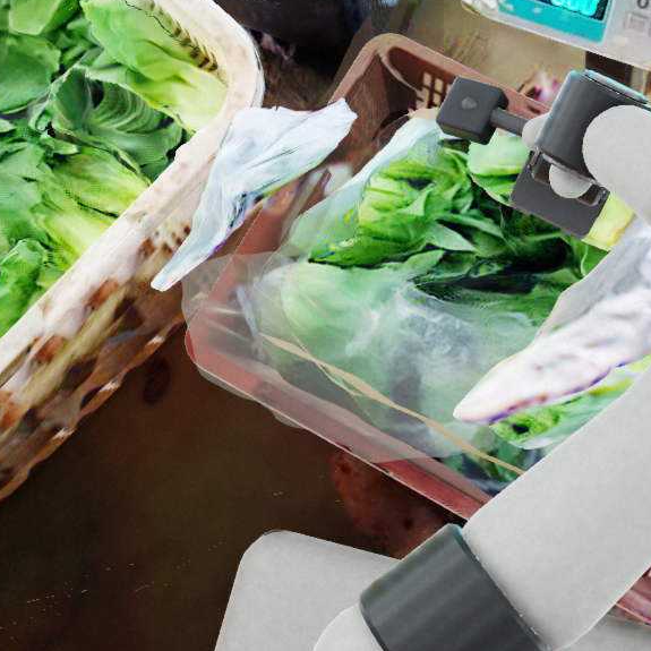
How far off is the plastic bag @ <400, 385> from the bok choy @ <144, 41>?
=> Around 0.39 m, point to point.
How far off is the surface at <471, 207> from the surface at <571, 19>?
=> Around 0.18 m, point to point.
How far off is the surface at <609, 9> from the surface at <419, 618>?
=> Around 0.69 m, point to point.
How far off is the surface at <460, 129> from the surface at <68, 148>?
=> Around 0.38 m, point to point.
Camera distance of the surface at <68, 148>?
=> It's roughly 1.45 m from the lens.
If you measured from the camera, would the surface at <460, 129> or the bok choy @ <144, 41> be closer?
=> Closer: the surface at <460, 129>
